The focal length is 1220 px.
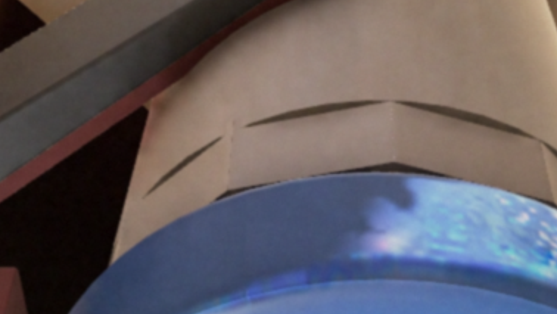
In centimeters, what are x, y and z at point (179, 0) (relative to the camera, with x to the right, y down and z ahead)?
(-1.4, -2.2, 17.6)

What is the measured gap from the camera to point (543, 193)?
14.6 centimetres

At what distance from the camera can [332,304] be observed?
0.125 metres

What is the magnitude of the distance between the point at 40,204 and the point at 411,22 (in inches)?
26.67

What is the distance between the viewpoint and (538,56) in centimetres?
17.7

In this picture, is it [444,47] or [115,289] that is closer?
[115,289]

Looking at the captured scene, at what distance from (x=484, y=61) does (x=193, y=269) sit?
0.056m

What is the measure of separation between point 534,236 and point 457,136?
22 mm

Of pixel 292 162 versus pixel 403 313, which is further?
pixel 292 162

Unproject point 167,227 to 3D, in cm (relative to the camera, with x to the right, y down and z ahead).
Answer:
(-1.3, 0.8, 14.0)

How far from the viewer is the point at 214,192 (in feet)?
0.484

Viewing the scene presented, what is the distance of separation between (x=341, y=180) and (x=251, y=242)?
1.3 centimetres

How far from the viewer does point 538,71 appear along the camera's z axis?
172 millimetres

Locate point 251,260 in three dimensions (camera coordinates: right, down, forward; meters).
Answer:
(-0.003, 0.011, 0.128)

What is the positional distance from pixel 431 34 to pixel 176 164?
0.039 m

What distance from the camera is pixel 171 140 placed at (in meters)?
0.166

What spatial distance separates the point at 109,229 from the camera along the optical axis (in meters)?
0.835

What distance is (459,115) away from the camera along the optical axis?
15.3 centimetres

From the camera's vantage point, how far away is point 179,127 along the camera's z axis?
167 millimetres
